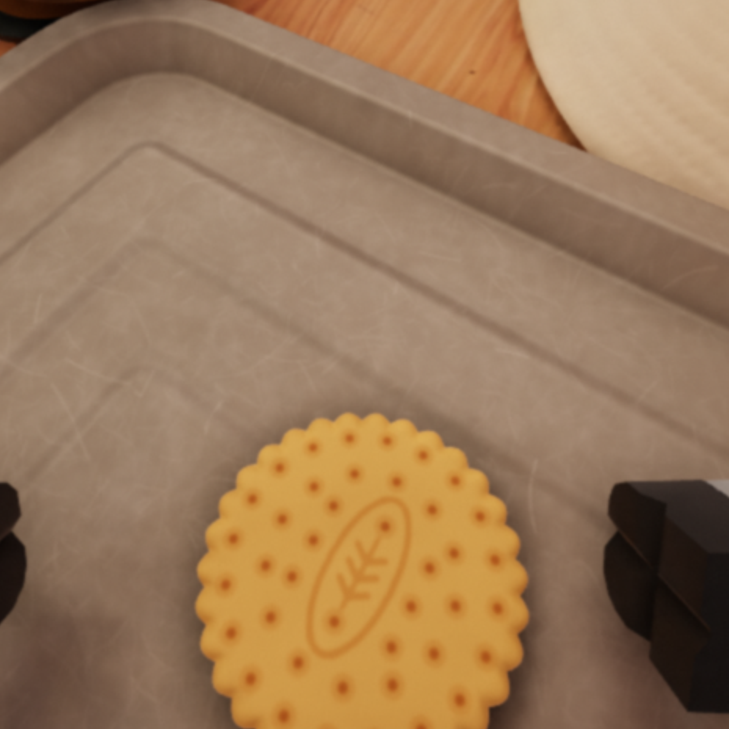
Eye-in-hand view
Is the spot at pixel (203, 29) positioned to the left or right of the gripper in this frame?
left

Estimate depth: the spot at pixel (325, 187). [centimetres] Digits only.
12.0

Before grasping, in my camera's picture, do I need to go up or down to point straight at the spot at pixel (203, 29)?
up

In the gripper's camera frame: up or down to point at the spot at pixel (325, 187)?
up

